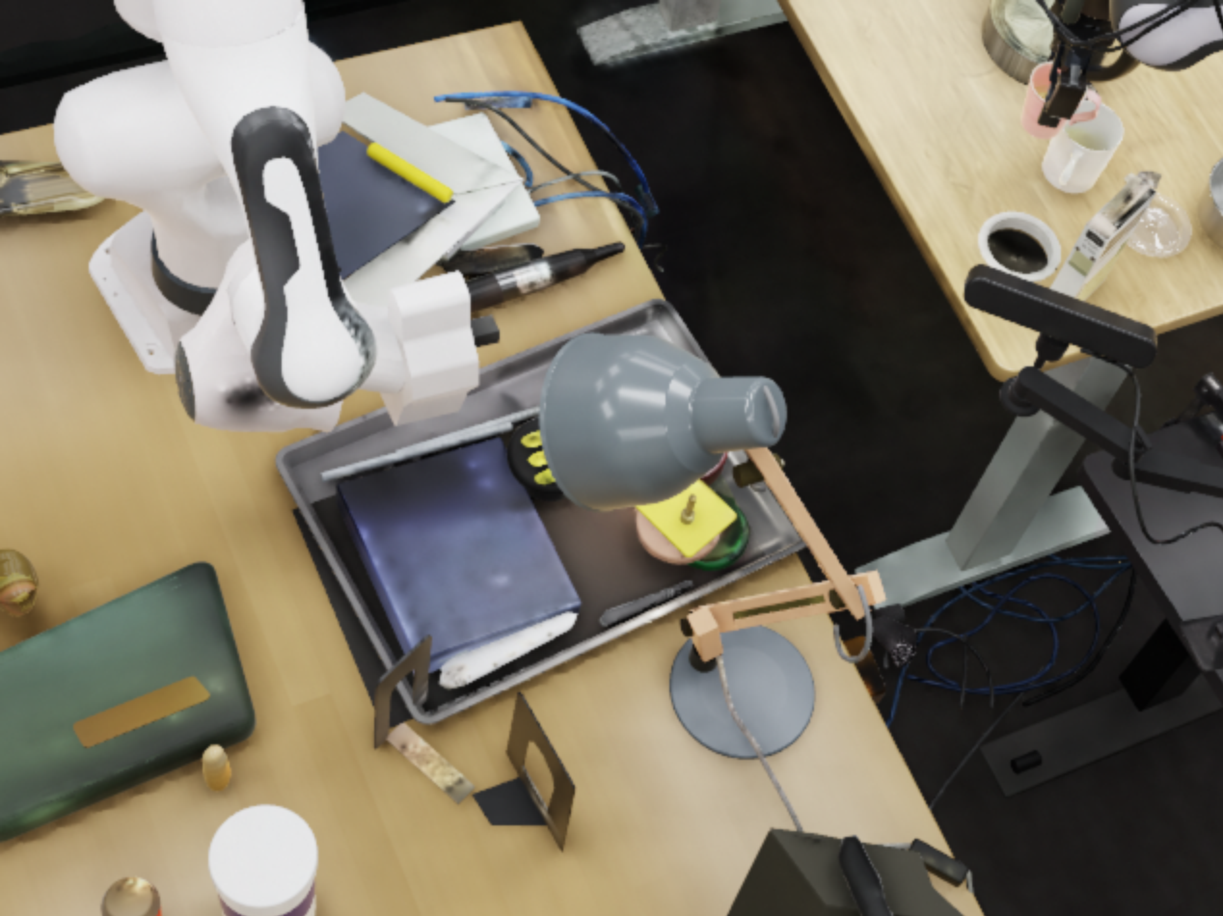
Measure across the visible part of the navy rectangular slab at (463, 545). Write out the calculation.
Real size ≈ 18.0 cm
Edges: (373, 586), (535, 513)
Size in the image = √((535 - 373)² + (586 - 513)²) = 178 px
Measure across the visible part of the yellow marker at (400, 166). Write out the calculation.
Real size ≈ 10.7 cm
Edges: (368, 146), (451, 198)
Size in the image = √((451 - 368)² + (198 - 146)²) = 98 px
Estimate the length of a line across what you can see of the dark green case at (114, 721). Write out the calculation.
Real size ≈ 17.0 cm
Edges: (71, 619), (141, 784)
Size in the image = √((141 - 71)² + (784 - 619)²) = 179 px
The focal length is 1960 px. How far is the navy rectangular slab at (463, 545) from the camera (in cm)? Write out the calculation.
Depth = focal length · real size / size in the image = 1960 · 18.0 / 178 = 198.2 cm
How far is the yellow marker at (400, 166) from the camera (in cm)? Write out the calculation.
Depth = focal length · real size / size in the image = 1960 · 10.7 / 98 = 214.0 cm
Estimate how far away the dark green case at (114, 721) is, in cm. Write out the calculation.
Depth = focal length · real size / size in the image = 1960 · 17.0 / 179 = 186.1 cm
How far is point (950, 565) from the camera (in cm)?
277.6
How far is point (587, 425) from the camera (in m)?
1.526
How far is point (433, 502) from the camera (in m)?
1.938
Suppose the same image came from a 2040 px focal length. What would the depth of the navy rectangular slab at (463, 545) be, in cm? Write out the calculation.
Depth = focal length · real size / size in the image = 2040 · 18.0 / 178 = 206.3 cm
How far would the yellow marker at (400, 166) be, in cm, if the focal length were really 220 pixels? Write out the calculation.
Depth = focal length · real size / size in the image = 220 · 10.7 / 98 = 24.0 cm
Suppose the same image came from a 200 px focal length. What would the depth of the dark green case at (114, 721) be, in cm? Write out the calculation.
Depth = focal length · real size / size in the image = 200 · 17.0 / 179 = 19.0 cm
